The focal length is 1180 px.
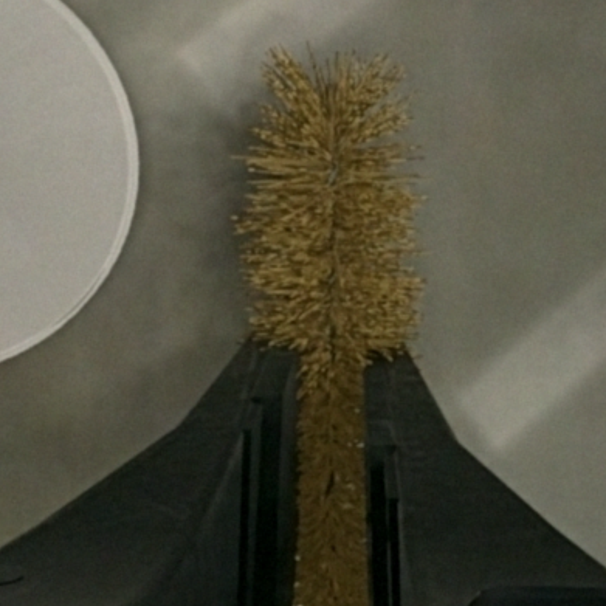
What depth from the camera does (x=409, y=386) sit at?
5.02 inches

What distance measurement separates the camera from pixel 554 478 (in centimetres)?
18.0

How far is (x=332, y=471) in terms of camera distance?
148mm

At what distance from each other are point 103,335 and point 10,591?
9.5 cm

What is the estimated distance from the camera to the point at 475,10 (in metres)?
0.17

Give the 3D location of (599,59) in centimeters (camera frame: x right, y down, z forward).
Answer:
(4.3, -3.5, 16.9)

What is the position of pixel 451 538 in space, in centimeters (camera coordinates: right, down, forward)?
(1.1, 1.7, 8.7)

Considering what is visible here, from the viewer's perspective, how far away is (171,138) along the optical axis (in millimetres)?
164

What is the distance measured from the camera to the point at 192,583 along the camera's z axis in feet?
0.29

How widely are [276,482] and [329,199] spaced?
0.04 meters

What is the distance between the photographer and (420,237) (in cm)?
17.0

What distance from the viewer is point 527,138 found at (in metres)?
0.17

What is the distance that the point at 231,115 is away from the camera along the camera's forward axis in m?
0.17

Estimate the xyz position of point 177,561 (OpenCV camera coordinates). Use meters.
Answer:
(-0.009, 0.018, 0.083)
